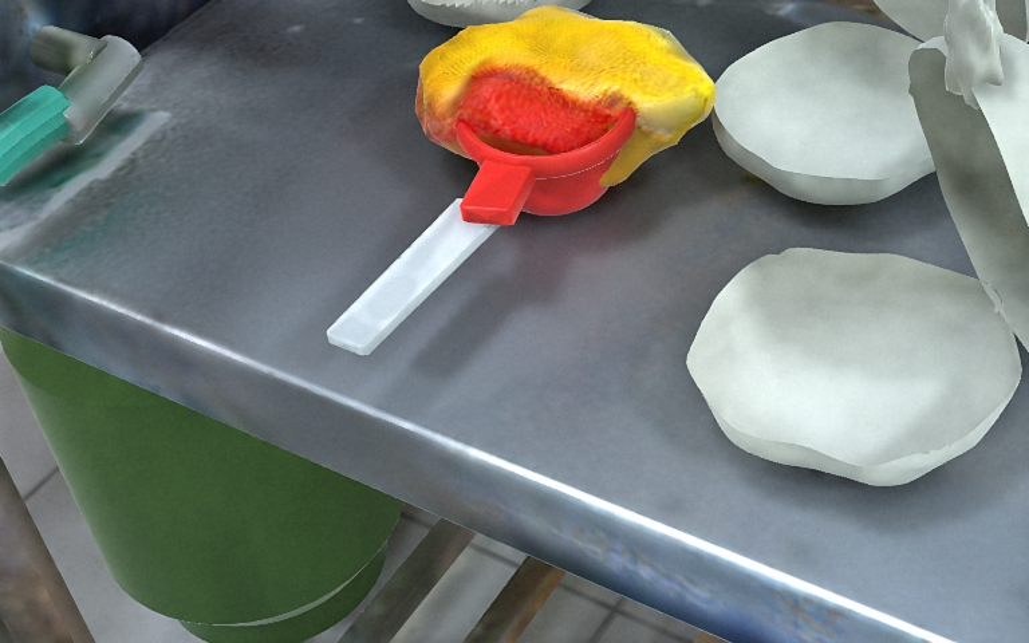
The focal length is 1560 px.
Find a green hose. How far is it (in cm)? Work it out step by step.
Location: (47, 126)
Endpoints: (7, 108), (42, 152)
Size in the image = √((42 - 7)² + (152 - 108)²) = 56 px
Actual size ≈ 1.7 cm
Depth = focal length × actual size / size in the image = 1560 × 1.7 / 56 = 47.4 cm
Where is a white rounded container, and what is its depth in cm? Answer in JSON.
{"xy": [929, 348], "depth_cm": 41.2}
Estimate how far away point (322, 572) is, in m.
1.329
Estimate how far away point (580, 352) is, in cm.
42.9
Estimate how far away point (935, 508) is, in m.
0.375
